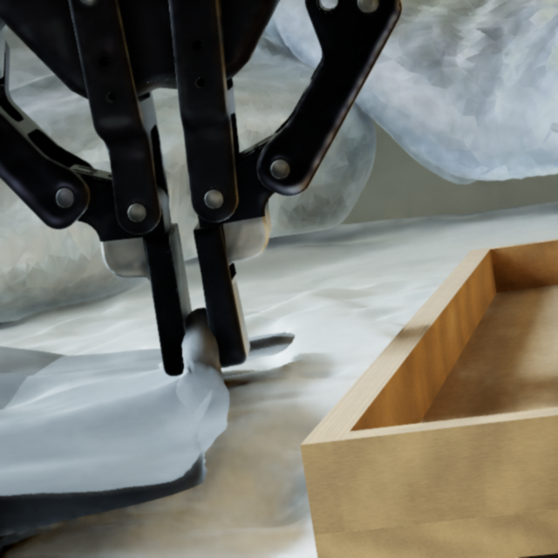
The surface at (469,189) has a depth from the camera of 1670 millimetres.
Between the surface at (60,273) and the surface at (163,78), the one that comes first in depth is the surface at (163,78).
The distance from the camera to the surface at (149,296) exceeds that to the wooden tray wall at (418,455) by 843 millimetres.
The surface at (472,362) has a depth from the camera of 507 millimetres.
